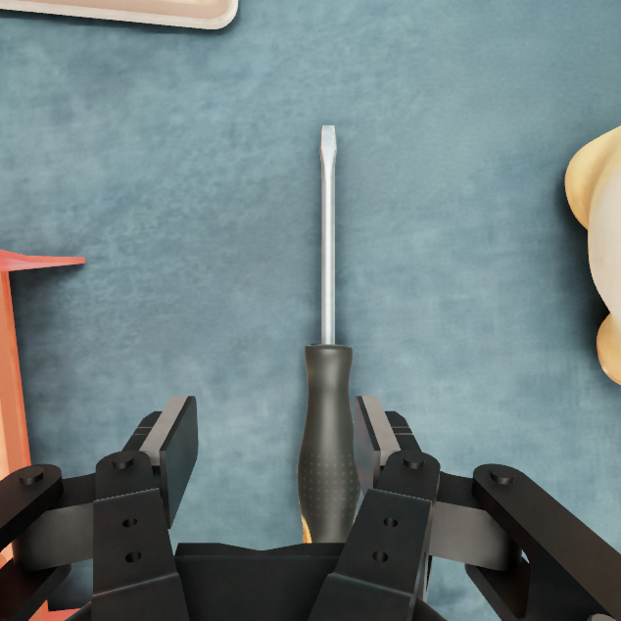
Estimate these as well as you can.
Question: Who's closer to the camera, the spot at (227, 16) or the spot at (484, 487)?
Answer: spot at (484, 487)

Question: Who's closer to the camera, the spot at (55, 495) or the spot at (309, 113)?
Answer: spot at (55, 495)

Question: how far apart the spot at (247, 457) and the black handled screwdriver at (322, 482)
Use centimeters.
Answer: 4.5

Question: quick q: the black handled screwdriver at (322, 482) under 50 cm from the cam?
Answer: Yes

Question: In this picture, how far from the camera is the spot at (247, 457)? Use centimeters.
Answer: 24.8

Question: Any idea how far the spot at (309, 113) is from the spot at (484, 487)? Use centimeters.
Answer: 19.0

